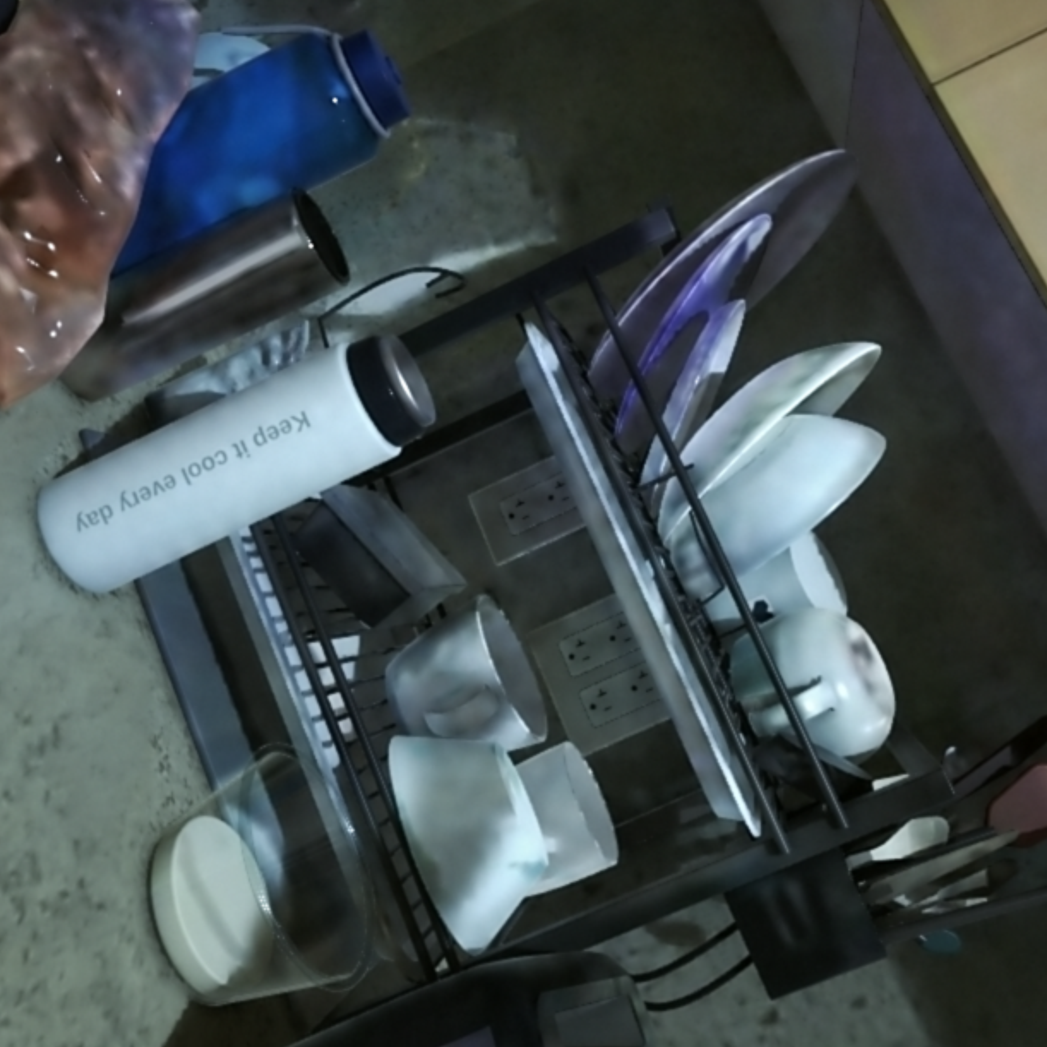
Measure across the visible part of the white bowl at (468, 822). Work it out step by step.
Physical span ≈ 11.8 cm
Edges: (435, 738), (507, 918)
Span in pixels = √((507 - 435)² + (918 - 738)²) = 194 px
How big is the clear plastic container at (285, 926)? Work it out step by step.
Physical span ≈ 11.4 cm
Edges: (242, 771), (270, 995)
Span in pixels = √((270 - 242)² + (995 - 771)²) = 226 px
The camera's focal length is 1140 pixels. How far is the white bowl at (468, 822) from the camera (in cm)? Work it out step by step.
Depth = focal length × physical span / span in pixels = 1140 × 11.8 / 194 = 69.3 cm
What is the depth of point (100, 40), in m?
0.697
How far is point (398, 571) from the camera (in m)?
0.737
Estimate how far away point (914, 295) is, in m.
0.999
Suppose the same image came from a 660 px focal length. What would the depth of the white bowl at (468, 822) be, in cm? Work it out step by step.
Depth = focal length × physical span / span in pixels = 660 × 11.8 / 194 = 40.1 cm
